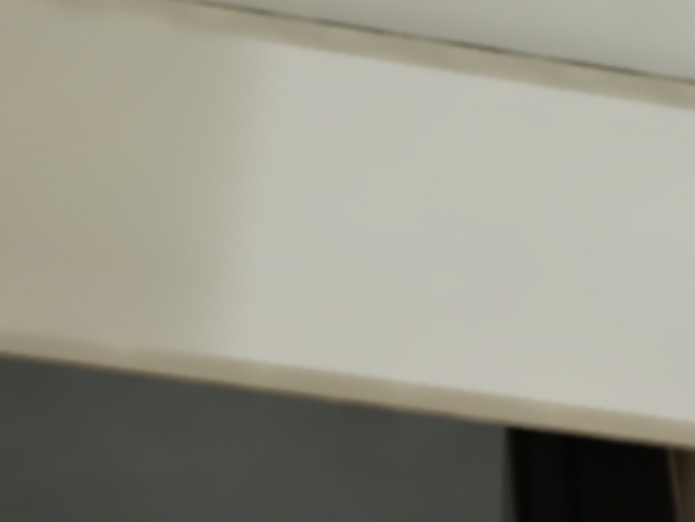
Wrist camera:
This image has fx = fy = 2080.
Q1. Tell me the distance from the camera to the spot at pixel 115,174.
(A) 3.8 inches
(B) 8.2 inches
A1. A

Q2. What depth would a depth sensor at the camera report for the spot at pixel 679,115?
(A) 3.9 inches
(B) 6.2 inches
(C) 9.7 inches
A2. A

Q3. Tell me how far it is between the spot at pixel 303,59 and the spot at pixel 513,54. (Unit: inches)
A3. 0.4 inches.

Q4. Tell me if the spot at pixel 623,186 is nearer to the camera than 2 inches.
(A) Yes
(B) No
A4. B

